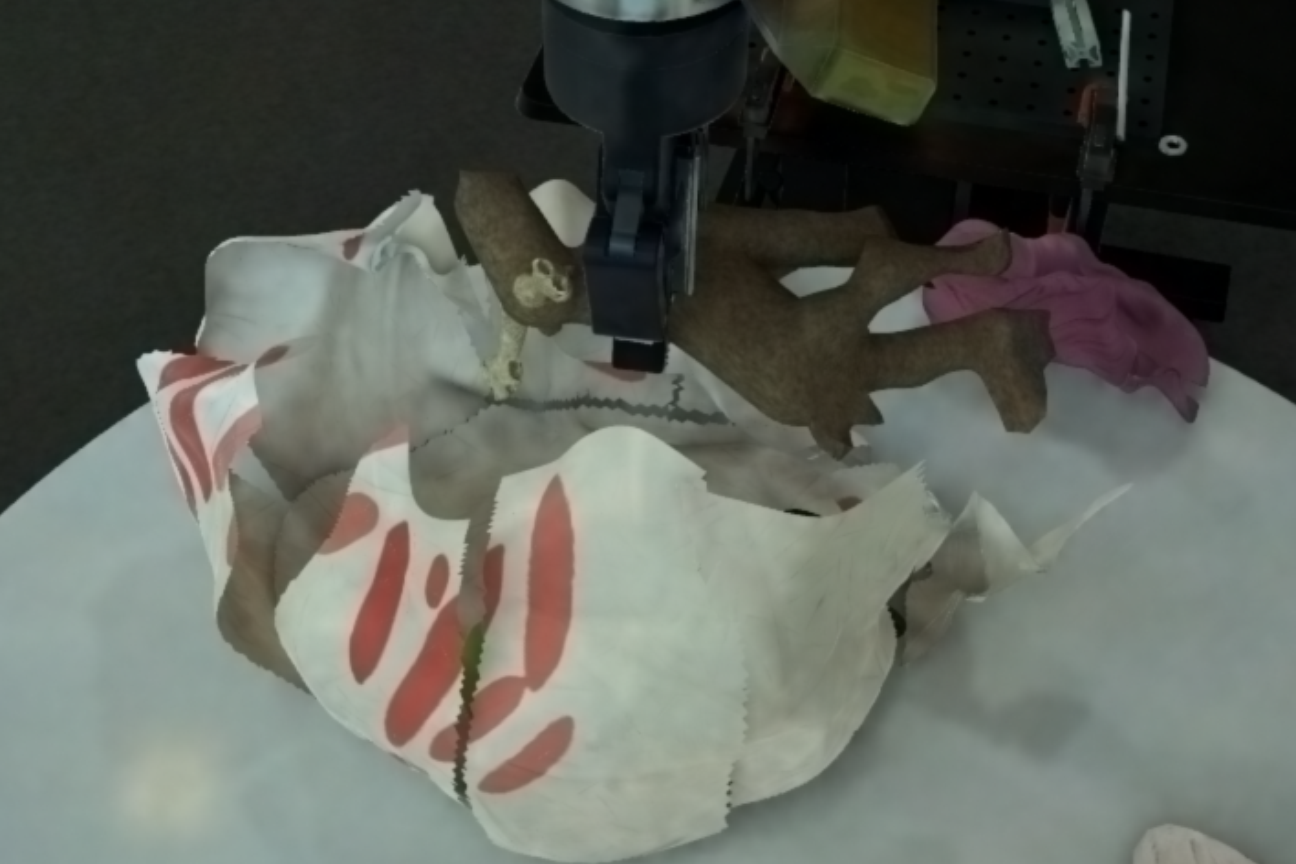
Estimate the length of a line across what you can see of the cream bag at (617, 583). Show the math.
Actual size ≈ 38.9 cm
Edges: (148, 390), (880, 691)
Size in pixels = √((880 - 148)² + (691 - 390)²) = 791 px
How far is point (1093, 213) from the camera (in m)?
1.225
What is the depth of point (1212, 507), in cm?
105.6
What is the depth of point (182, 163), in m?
2.431
